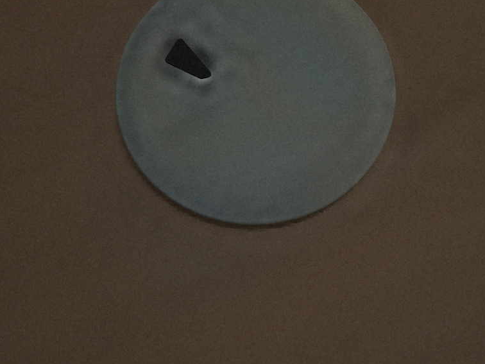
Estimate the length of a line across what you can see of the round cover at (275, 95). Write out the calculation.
Real size ≈ 7.5 cm
Edges: (114, 95), (395, 95)
Apparent size = 395 - 114 = 281 px
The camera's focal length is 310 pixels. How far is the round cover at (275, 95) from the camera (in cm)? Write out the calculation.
Depth = focal length × real size / apparent size = 310 × 7.5 / 281 = 8.3 cm
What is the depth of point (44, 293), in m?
0.078
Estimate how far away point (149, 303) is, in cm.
7.7
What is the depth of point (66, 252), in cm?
8.0
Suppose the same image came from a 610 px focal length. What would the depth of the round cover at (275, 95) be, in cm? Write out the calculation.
Depth = focal length × real size / apparent size = 610 × 7.5 / 281 = 16.3 cm
